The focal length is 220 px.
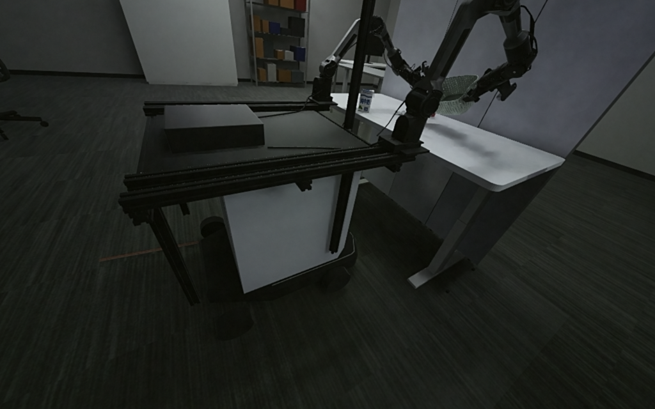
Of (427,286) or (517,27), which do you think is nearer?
(517,27)

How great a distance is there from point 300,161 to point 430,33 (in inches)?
51.31

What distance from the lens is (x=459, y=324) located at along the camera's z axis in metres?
1.077

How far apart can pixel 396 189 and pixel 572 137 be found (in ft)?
3.345

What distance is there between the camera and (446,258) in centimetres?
120.4

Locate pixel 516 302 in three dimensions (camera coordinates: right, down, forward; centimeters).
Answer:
(104.4, 54.2, 121.5)

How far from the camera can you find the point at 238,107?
0.788 meters

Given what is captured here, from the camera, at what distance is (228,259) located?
3.471 ft

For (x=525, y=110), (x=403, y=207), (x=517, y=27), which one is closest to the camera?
(x=517, y=27)

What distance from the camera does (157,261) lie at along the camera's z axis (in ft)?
3.831

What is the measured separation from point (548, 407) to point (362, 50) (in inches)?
60.43

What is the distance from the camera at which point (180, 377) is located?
802 millimetres

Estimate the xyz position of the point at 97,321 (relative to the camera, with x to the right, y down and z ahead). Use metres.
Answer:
(-0.958, 0.486, 0.916)

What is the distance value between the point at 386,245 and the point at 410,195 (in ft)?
1.633

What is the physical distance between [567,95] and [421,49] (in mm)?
803

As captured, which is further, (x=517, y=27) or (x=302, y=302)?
(x=302, y=302)

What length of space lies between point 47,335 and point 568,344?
226.9 centimetres

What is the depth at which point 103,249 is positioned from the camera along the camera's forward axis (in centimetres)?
118.9

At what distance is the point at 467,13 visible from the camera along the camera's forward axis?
55.2 centimetres

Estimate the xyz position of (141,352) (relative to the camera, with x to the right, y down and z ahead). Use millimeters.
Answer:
(-719, 571, 848)

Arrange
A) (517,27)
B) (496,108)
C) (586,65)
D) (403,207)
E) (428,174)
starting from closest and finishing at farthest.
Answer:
(517,27) → (586,65) → (496,108) → (428,174) → (403,207)

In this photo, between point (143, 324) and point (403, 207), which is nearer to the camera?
point (143, 324)

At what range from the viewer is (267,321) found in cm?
99.1
